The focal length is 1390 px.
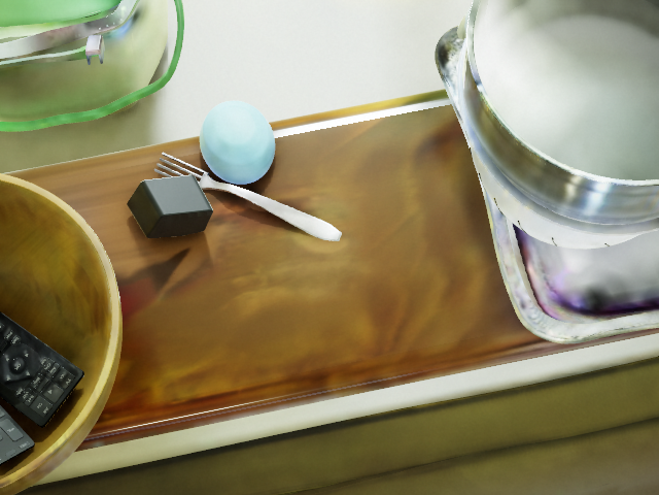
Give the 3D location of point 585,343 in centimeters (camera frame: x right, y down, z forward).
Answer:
(22.7, 8.6, 123.7)

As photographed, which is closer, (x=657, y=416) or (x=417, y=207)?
(x=417, y=207)

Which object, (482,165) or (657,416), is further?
(657,416)

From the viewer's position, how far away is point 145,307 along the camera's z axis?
124.1 cm

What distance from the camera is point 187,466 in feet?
5.149

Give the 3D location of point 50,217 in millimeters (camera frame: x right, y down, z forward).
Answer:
(-233, -25, 1165)

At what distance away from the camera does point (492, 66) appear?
3.862ft

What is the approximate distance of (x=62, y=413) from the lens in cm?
116.7

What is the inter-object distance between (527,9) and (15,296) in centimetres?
50.9

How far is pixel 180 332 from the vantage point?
1.231 m

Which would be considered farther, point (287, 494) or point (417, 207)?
point (287, 494)

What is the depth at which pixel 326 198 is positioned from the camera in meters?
1.280

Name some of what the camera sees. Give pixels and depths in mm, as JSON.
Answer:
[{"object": "fork", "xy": [302, 223], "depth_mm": 1266}, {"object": "small dark grey box", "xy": [154, 215], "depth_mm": 1227}, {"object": "black remote control", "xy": [51, 380], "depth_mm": 1160}]

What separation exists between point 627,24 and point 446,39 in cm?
16.2

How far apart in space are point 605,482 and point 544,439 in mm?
82

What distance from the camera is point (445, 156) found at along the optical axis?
1295 millimetres

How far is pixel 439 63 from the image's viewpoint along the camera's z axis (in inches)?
49.28

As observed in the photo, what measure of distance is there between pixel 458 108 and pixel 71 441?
17.68 inches
